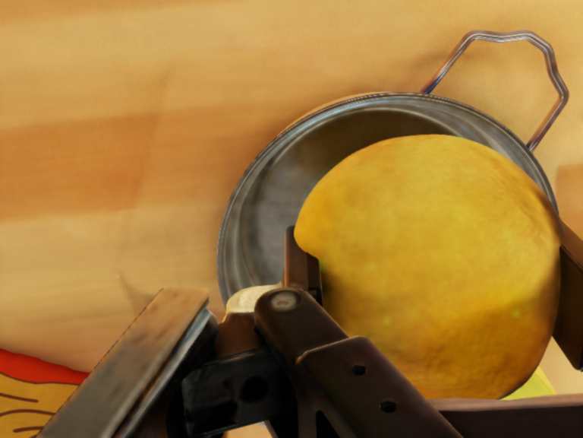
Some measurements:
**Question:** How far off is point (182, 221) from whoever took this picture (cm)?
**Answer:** 21.7 centimeters or so.

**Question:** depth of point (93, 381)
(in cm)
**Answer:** Roughly 9.6 centimeters.

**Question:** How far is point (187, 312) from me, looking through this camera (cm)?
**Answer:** It's roughly 11.2 centimeters from the lens.

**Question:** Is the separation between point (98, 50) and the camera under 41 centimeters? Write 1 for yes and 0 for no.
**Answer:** 1

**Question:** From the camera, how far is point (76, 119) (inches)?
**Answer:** It's about 8.0 inches away.

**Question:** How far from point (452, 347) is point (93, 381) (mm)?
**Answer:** They're about 72 millimeters apart.

